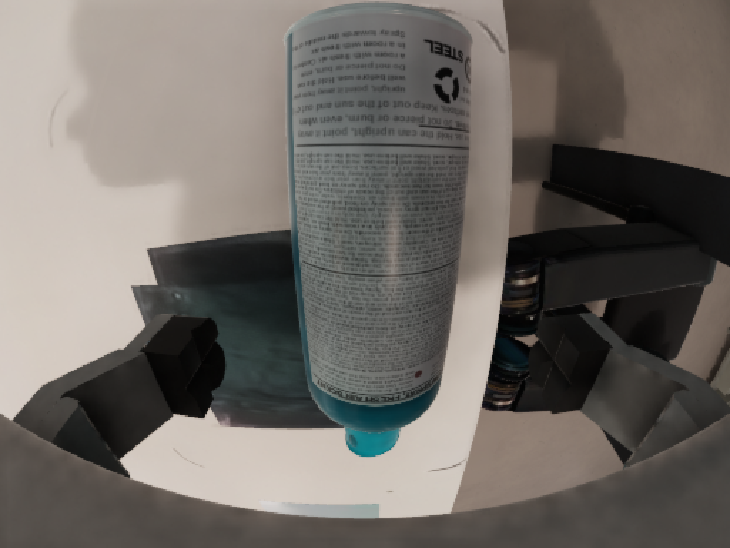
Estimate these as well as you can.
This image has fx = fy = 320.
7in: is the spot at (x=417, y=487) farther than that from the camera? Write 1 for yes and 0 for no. 1
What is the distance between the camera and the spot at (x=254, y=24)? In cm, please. 11.4cm
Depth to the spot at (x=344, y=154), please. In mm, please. 82mm
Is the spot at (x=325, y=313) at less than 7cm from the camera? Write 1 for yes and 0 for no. 0
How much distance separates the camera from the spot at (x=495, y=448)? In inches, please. 54.6in
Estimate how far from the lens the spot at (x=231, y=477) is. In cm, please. 25.0cm
